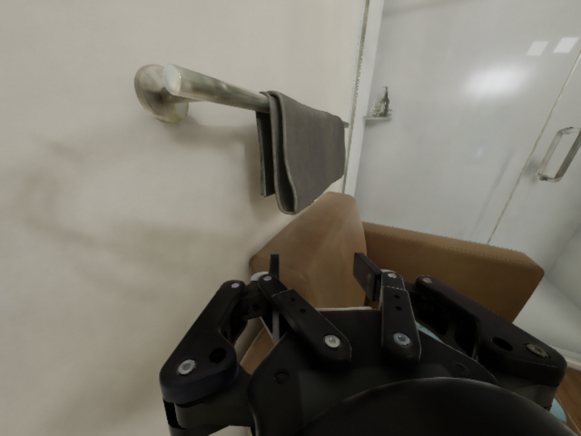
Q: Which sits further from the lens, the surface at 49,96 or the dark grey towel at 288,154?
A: The dark grey towel at 288,154
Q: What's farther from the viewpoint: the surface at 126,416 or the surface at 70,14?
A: The surface at 126,416
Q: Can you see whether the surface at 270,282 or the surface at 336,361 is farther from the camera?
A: The surface at 270,282
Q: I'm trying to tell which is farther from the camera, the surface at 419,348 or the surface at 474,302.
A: The surface at 474,302
